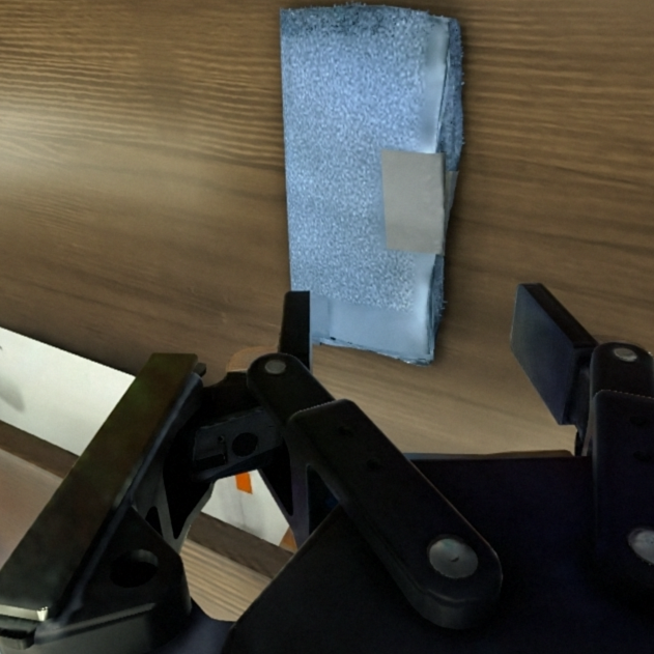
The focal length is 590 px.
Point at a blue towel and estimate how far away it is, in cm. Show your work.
Position in the image: (385, 100)
Endpoints: (370, 5), (382, 354)
Size in pixels = √((382 − 370)² + (354 − 5)²) = 349 px
Physical size ≈ 16.4 cm
Depth = focal length × physical size / size in pixels = 590 × 16.4 / 349 = 27.7 cm
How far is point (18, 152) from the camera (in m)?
0.39
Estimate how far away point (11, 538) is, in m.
0.33
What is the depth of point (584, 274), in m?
0.26
